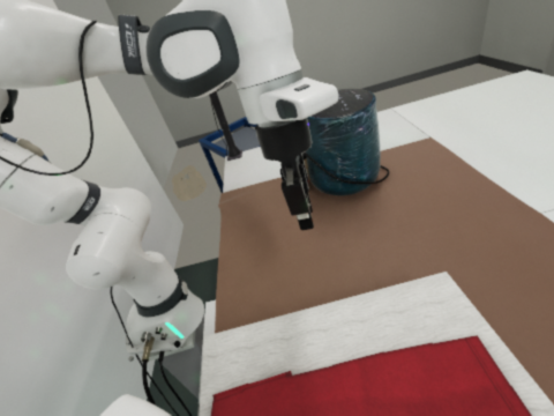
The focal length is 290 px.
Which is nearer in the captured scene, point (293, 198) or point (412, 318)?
point (293, 198)

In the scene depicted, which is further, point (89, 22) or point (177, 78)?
point (89, 22)

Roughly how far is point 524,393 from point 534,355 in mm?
166

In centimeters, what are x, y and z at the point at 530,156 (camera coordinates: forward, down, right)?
(86.0, -15.1, 74.6)

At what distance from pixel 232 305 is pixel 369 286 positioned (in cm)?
32.4

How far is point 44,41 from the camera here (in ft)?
1.151

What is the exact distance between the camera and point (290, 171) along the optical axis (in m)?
0.403

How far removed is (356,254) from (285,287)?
194 mm

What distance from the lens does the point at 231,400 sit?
417mm

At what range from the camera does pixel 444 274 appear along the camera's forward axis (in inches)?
20.17

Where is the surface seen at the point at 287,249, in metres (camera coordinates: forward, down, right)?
(0.796, 0.113, 0.029)

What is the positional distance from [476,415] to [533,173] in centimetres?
73.4

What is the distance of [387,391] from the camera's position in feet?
1.280

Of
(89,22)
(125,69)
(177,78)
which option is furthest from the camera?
(125,69)

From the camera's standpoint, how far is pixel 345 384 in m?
0.408

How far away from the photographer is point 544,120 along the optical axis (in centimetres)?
98.2

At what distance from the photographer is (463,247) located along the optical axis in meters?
0.670
